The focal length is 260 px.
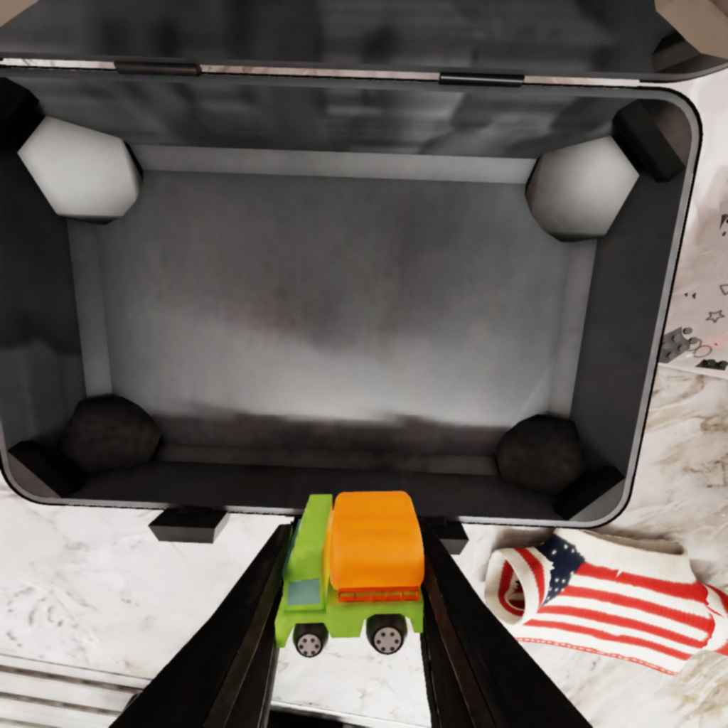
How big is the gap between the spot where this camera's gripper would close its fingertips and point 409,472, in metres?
0.103

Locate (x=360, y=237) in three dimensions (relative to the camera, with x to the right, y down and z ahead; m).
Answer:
(-0.002, -0.083, 0.173)

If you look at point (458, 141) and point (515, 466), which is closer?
point (458, 141)

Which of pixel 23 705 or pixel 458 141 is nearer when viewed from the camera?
pixel 458 141

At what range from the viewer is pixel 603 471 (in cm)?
14.8

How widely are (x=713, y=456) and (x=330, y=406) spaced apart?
0.286m

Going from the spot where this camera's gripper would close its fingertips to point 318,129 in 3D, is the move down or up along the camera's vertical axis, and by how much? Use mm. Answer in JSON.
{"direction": "up", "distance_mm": 184}

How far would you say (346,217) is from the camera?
17.1 centimetres

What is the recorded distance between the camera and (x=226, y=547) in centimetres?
21.2

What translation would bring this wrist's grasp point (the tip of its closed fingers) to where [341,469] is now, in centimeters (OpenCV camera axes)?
(-1.2, 1.5, 9.5)

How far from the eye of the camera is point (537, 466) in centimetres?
17.4

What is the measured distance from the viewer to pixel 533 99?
11.7cm

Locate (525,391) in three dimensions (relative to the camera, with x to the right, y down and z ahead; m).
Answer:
(0.114, 0.019, 0.186)

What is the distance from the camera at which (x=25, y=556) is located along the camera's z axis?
0.217 m

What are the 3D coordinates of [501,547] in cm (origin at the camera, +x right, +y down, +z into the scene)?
(10.9, 14.5, 20.8)

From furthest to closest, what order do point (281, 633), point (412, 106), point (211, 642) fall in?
point (412, 106) → point (281, 633) → point (211, 642)

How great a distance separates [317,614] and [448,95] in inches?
7.81

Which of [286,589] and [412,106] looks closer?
[286,589]

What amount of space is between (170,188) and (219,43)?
0.300ft

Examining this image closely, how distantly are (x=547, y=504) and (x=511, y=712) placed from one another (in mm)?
149

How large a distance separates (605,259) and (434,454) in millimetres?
162

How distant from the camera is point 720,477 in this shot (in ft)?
0.646

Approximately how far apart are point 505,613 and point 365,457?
0.151m

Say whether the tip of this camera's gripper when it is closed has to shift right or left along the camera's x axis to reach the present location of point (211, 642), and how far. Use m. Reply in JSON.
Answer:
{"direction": "left", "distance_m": 0.025}

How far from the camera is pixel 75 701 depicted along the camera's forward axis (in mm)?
237

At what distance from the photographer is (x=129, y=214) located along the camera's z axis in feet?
0.565

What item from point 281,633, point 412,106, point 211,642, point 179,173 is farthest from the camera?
point 179,173
